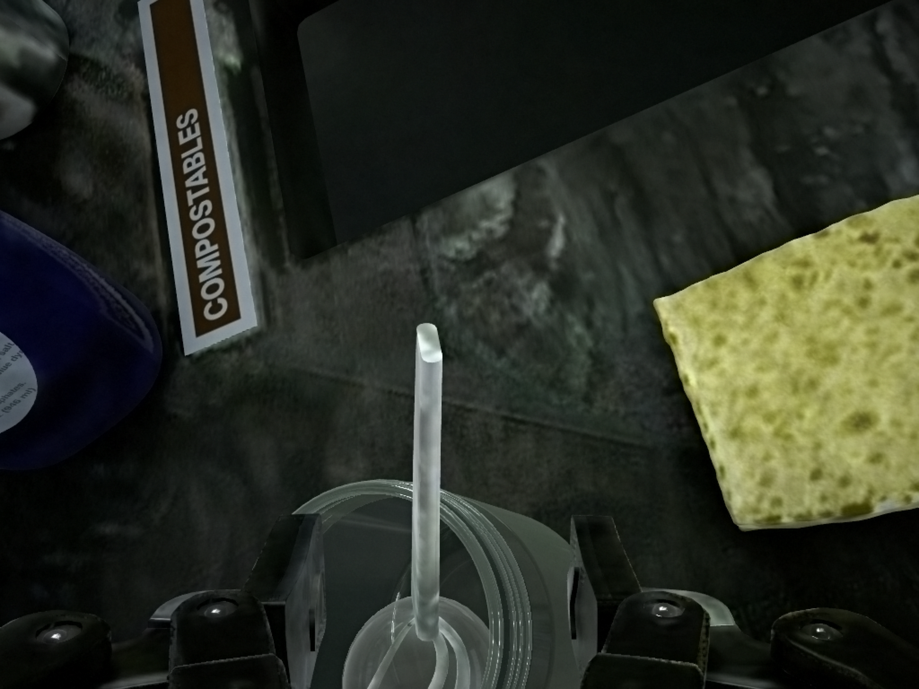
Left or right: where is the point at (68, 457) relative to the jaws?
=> Looks like left.
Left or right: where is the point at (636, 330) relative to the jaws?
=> Looks like right.
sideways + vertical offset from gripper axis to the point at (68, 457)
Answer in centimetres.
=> It's 15 centimetres to the left and 4 centimetres down in the gripper's frame.
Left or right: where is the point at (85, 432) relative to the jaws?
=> Looks like left.
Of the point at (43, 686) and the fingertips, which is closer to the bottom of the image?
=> The point at (43, 686) is nearer the bottom of the image than the fingertips.
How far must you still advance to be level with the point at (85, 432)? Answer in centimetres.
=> Close to 20 centimetres.
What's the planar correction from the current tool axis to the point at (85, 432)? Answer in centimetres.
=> To line the gripper up with the point at (85, 432) in its own frame, it should move 14 centimetres to the left and 3 centimetres down.
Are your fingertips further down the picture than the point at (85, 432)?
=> Yes.
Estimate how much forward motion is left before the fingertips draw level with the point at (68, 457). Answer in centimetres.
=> Still 21 centimetres.
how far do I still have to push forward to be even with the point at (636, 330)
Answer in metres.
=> Approximately 0.14 metres.
